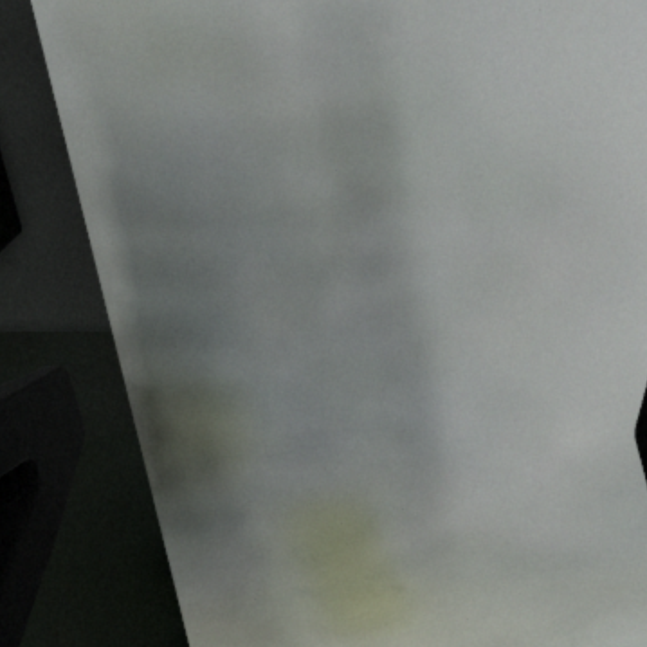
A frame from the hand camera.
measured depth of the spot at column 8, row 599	9.1 cm
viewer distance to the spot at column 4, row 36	72.0 cm
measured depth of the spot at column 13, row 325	91.2 cm
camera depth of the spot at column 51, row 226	83.1 cm
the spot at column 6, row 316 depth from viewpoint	90.2 cm
